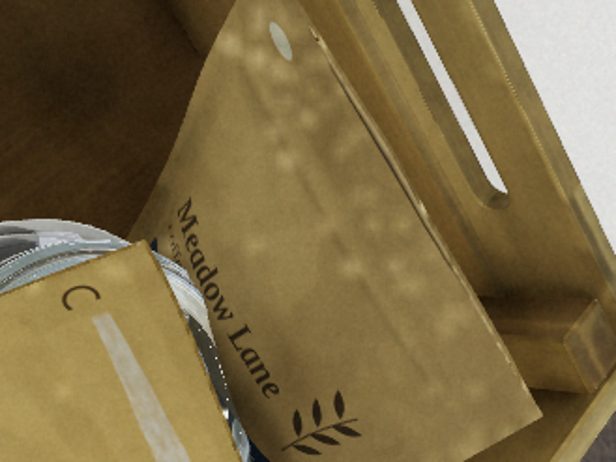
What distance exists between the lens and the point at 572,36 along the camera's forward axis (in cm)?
56.6

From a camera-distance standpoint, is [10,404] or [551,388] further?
[551,388]

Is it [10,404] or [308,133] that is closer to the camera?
[10,404]

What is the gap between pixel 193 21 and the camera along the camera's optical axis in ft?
1.338

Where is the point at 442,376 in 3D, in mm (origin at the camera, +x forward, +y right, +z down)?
(263, 31, 34)

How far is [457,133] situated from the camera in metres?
0.367

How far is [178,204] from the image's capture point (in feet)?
1.058

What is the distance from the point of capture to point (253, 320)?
0.305 metres

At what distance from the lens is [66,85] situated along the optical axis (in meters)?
0.384

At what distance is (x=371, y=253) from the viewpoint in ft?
0.869

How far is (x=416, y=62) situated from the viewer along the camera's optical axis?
0.357m

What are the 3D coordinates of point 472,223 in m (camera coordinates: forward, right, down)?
(0.379, 0.055, -0.003)

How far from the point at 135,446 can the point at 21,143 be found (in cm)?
16.2

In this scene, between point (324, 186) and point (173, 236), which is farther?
point (173, 236)

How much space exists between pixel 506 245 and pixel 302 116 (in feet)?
0.431

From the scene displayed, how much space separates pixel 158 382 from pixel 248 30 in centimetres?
8.8

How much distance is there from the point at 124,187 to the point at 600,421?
177mm
